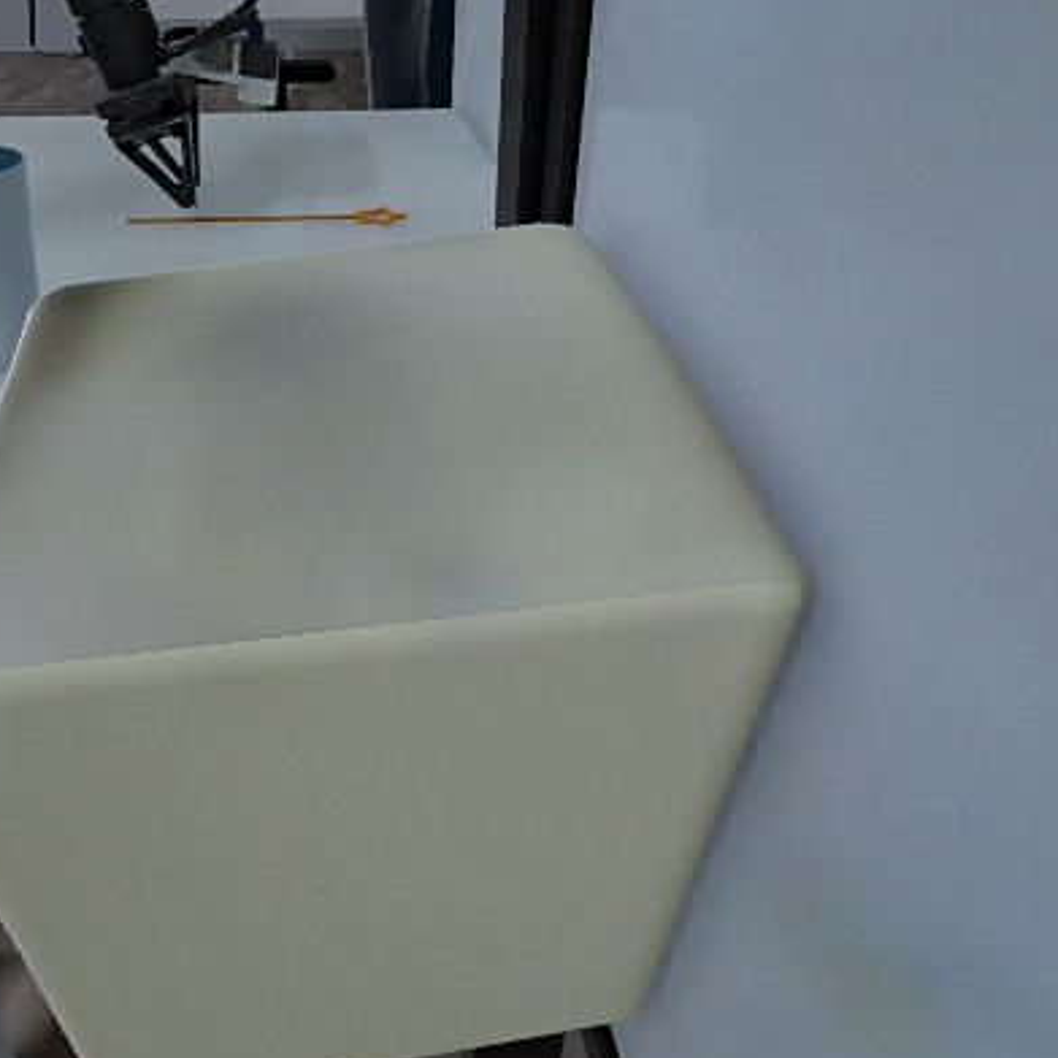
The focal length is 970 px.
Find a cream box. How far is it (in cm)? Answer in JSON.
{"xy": [255, 737], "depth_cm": 10.6}
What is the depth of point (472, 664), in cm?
10.0
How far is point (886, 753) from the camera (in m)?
0.091
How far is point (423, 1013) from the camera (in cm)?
14.9
